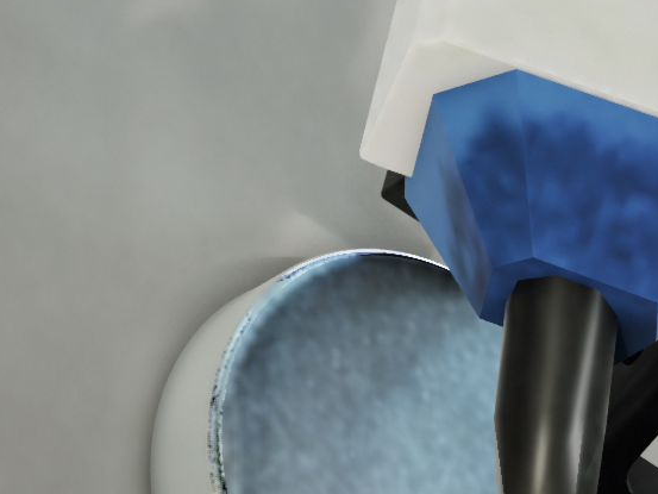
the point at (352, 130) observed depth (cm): 61
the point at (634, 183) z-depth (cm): 37
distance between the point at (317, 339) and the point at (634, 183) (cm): 20
